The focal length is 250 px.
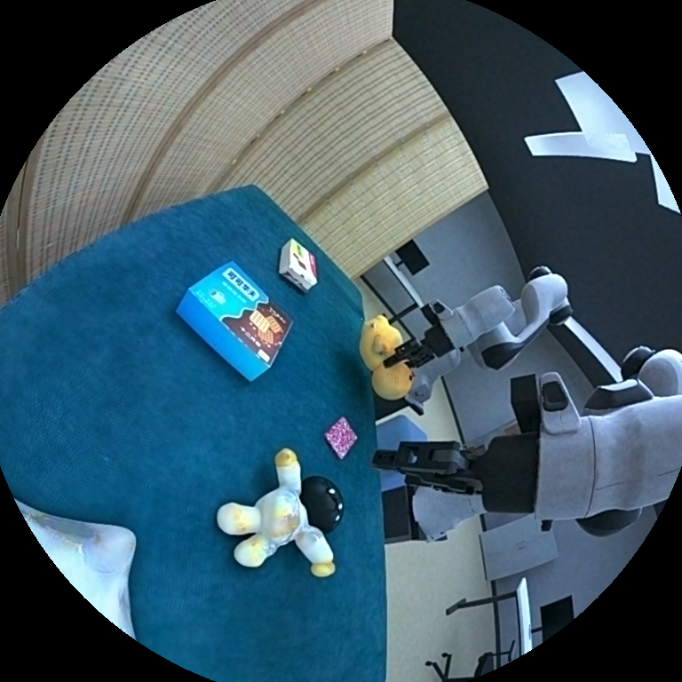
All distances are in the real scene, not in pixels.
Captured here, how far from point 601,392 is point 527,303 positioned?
528 millimetres

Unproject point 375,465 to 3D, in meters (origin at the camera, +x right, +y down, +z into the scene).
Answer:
(0.036, 0.130, 0.237)

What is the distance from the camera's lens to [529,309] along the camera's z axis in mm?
565

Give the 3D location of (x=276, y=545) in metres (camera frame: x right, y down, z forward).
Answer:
(-0.073, 0.232, 0.210)

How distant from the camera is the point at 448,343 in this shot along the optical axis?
0.528 metres

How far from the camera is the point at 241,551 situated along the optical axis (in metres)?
0.185

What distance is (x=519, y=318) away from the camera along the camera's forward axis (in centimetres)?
71.7

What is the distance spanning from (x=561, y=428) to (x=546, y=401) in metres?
0.032

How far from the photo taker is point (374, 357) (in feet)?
1.986

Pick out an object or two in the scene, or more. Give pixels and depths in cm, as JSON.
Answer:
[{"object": "white toy", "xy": [292, 509], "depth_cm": 22.5}, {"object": "cookie box", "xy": [228, 317], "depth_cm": 33.6}, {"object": "flat pink rectangle", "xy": [337, 438], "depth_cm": 46.4}, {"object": "yellow plush toy", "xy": [376, 337], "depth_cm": 58.0}]

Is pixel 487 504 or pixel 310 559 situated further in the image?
pixel 310 559

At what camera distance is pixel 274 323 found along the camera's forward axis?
42.0 centimetres

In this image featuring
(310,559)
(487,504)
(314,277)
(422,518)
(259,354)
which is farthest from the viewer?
(314,277)

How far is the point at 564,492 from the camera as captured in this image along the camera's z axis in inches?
4.03

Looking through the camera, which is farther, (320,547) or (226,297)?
(226,297)

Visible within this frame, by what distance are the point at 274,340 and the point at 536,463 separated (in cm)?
38.0

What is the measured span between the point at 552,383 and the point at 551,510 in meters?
0.109

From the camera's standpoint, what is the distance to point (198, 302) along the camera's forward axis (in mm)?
306
